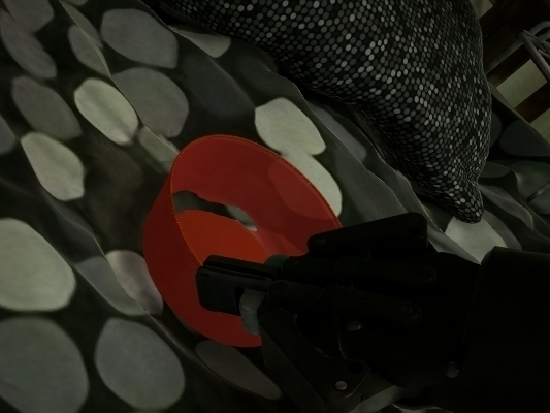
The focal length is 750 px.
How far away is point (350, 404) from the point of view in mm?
272

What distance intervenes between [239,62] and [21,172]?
24.2cm

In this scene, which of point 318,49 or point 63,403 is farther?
point 318,49

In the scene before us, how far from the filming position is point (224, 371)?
38.1 centimetres

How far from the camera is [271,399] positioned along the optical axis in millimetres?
369

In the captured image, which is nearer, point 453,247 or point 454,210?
point 453,247

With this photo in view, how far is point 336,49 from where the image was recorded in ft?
1.86

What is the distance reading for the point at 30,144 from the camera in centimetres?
37.9

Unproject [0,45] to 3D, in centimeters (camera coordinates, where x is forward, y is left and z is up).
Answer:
(39.3, 14.4, 8.4)

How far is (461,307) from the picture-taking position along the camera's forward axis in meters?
0.31

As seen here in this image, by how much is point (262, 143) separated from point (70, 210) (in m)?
0.17

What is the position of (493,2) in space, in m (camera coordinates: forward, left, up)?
(1.284, -0.375, 0.349)

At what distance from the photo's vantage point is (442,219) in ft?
2.14

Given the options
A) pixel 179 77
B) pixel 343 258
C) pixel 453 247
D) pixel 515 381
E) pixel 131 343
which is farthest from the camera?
pixel 453 247

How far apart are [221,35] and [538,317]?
367 mm

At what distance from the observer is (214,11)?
54.7 centimetres

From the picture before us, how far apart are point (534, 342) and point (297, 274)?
10.8cm

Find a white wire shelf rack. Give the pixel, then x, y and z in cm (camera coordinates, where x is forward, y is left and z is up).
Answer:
(529, 35), at (68.4, -23.2, 15.6)
